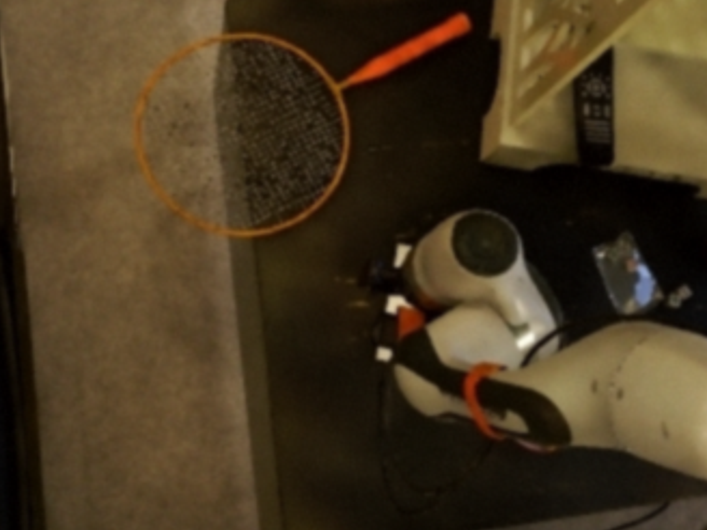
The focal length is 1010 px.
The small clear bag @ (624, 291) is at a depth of 147 cm.
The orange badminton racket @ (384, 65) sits 145 cm from the camera.
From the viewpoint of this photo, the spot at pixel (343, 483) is 136 cm away.
